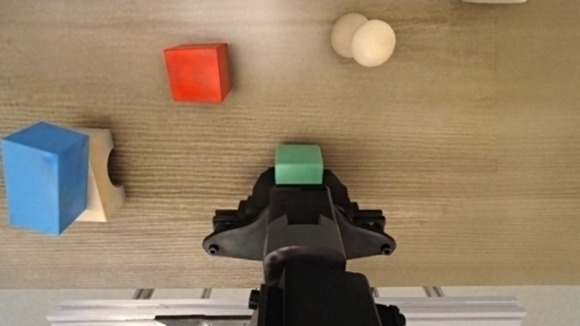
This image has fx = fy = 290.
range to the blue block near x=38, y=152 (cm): 15.2
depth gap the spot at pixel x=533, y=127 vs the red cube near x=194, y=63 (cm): 4.9
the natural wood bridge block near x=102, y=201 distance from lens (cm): 20.2
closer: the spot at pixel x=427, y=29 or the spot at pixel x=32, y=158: spot at pixel x=32, y=158
